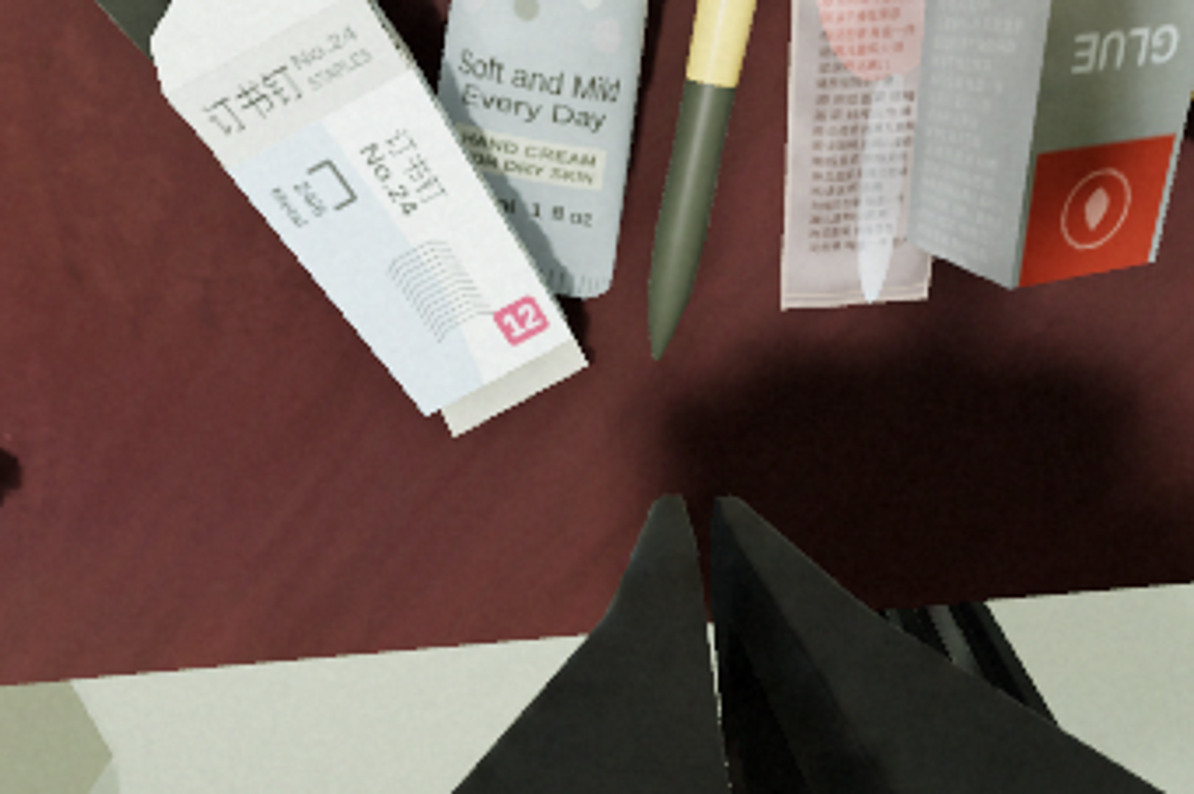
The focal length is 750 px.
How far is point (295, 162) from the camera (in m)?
0.116
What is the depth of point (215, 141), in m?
0.111
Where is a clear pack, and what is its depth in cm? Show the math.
Position in the image: (828, 204)
Edge pixels: (791, 61), (920, 64)
Span in pixels = √((920 - 791)² + (64 - 61)²) = 129 px
Physical span ≈ 2.2 cm
Depth = focal length · physical span / span in pixels = 750 · 2.2 / 129 = 12.8 cm
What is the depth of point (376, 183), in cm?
12.1
